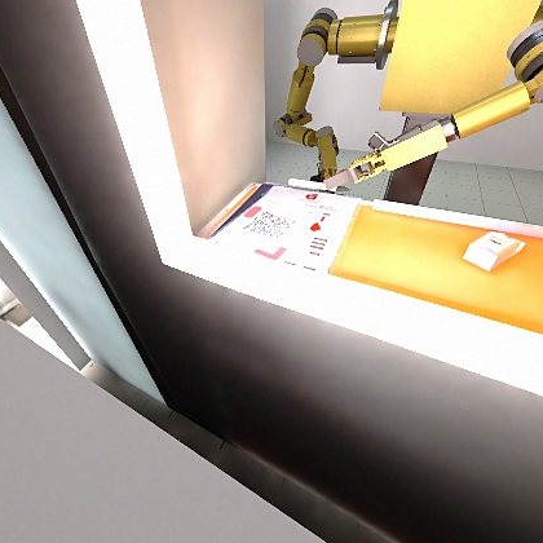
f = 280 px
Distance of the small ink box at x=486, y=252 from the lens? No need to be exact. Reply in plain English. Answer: The camera is 48 cm from the small ink box at x=486, y=252.
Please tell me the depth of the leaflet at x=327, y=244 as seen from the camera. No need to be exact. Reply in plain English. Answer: 53 cm.
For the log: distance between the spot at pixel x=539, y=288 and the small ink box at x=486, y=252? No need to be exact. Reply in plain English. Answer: Estimated: 8 cm.
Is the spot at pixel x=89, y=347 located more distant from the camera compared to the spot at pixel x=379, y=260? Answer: Yes.
